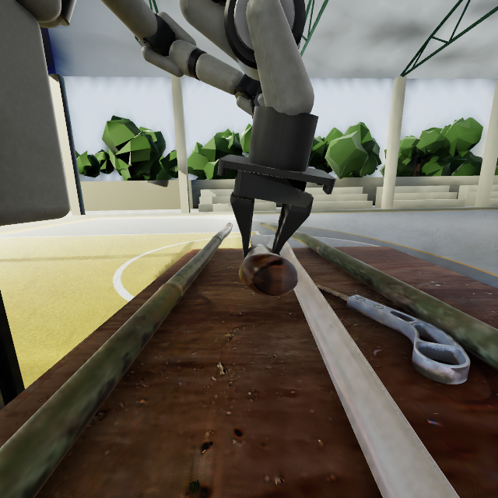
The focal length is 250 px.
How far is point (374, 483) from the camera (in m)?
0.114
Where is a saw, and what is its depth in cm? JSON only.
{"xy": [444, 372], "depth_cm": 17.1}
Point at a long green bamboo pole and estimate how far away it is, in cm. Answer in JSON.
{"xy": [419, 304], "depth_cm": 24.5}
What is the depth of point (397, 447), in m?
0.102
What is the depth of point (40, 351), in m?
1.355
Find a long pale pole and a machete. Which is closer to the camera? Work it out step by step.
Long pale pole: pixel (392, 450), depth ≈ 10.2 cm
Machete: pixel (256, 264), depth ≈ 16.9 cm
Depths: 10.2 < 16.9
Answer: long pale pole
